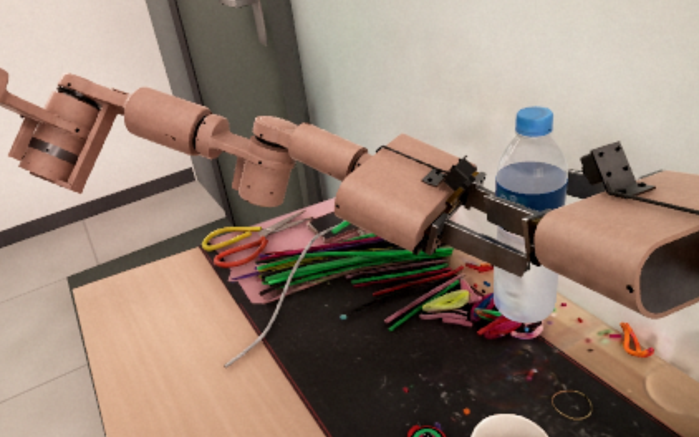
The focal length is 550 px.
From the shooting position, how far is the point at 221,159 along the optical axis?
2.236m

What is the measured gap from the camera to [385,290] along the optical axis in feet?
2.605

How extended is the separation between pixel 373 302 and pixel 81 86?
0.481 meters

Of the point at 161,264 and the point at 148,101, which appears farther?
the point at 161,264

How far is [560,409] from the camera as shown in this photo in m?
0.601

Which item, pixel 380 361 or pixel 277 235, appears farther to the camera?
pixel 277 235

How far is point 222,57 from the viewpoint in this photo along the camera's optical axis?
1.721 m

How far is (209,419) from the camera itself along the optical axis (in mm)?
643

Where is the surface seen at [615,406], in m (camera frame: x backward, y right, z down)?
(-0.598, 0.281, 0.199)

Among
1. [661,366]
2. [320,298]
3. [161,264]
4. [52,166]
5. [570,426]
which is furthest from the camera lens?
[161,264]

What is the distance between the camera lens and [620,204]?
15.92 inches

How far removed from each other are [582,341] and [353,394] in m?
0.286

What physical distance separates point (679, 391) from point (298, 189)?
43.22 inches

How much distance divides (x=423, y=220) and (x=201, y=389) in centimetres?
36.2

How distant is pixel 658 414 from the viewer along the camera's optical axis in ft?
1.930

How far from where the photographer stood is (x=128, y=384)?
2.310 ft

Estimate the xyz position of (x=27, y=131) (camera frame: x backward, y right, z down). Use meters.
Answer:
(-0.686, -0.409, -0.110)
